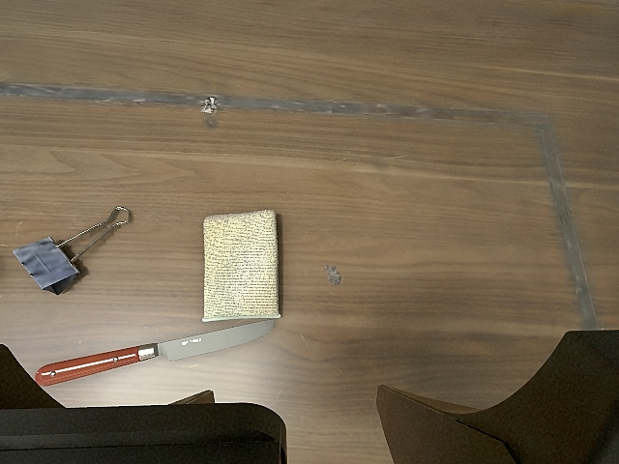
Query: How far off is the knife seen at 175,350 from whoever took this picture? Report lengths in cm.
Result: 30.1 centimeters.
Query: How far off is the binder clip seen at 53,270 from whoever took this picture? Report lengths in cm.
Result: 30.3 centimeters.
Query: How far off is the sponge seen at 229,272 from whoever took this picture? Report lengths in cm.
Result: 31.1 centimeters.
